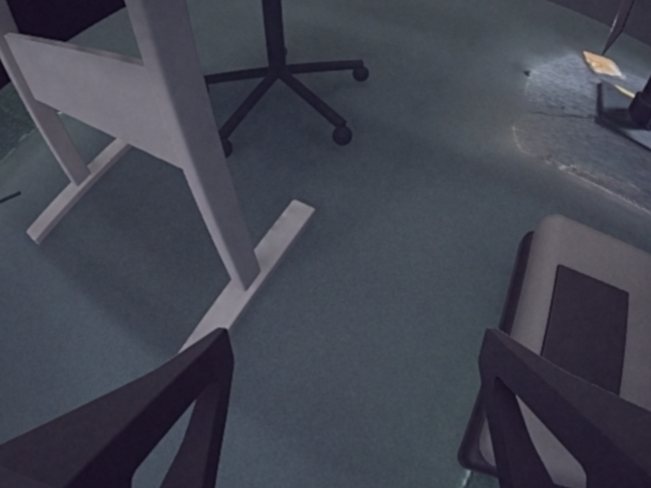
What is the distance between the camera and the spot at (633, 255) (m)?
0.594 meters
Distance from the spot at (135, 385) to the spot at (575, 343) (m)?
0.612 meters
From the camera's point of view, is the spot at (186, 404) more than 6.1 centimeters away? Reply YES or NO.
YES
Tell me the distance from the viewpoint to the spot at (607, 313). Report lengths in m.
0.530 meters
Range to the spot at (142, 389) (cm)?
7.2 centimeters
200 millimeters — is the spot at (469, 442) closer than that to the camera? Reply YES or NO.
NO
